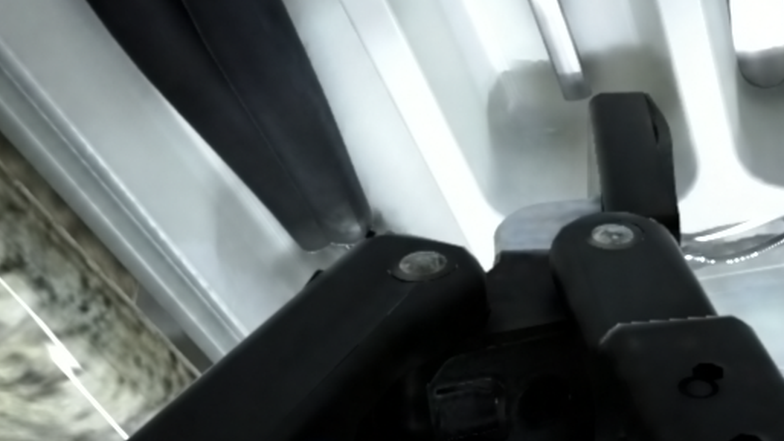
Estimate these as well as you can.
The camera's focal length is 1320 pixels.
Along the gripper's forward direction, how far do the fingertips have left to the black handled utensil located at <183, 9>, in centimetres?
About 15.5cm.

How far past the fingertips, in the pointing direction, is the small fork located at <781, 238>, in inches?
About 8.1in.

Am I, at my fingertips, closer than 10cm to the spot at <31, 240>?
No.

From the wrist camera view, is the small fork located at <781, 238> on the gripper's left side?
No.

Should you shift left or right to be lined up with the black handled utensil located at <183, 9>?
Left.

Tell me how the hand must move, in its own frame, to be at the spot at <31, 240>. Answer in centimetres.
Left by 13.2cm, then down by 5.5cm, then forward by 8.0cm.

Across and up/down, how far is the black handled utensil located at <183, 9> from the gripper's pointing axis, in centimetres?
Left by 11.5cm, then down by 3.2cm.

